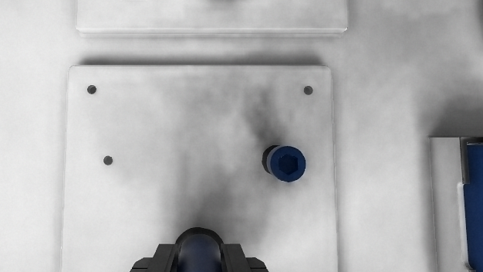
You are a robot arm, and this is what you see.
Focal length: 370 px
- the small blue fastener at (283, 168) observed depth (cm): 13.6
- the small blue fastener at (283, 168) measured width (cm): 1.4
